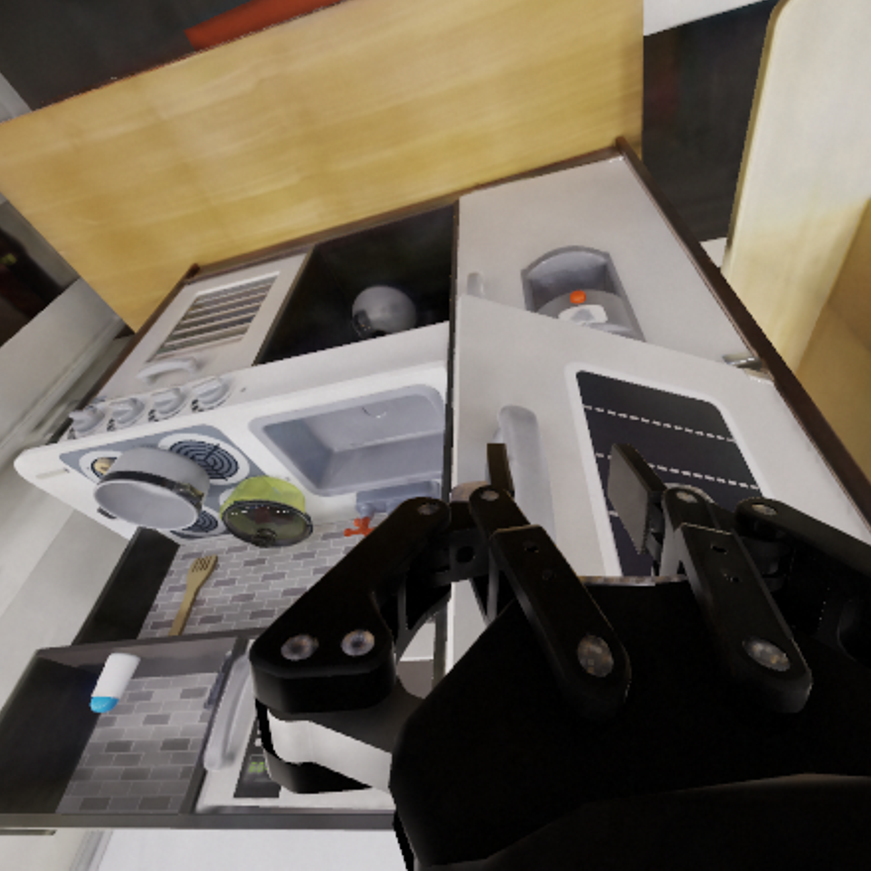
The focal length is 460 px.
jaw tip to the point at <717, 485> distance: 0.163 m
gripper advance to level with the point at <679, 462>: 0.104 m
lens-to-point at <547, 434> distance: 0.265 m
the point at <679, 462> horizontal side vs hand: right
